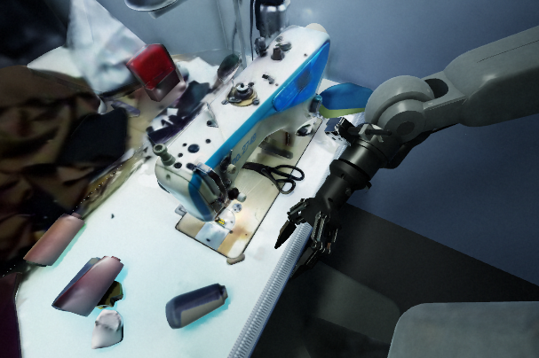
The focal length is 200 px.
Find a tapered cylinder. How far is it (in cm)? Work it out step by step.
Position in the image: (202, 306)
Edges: (190, 291), (203, 317)
Apparent size = √((203 − 190)² + (317 − 291)²) = 29 px
Actual size ≈ 5.5 cm
Distance from the camera = focal length × actual size / apparent size = 200 × 5.5 / 29 = 37.9 cm
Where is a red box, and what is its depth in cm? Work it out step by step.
Position in the image: (150, 67)
Edges: (140, 82), (171, 58)
Apparent size = √((171 − 140)² + (82 − 58)²) = 39 px
Actual size ≈ 14.2 cm
Distance from the camera = focal length × actual size / apparent size = 200 × 14.2 / 39 = 72.8 cm
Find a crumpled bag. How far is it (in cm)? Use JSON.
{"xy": [98, 65], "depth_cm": 65.8}
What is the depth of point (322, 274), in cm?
93.5
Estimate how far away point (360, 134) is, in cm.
25.8
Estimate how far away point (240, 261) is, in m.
0.469
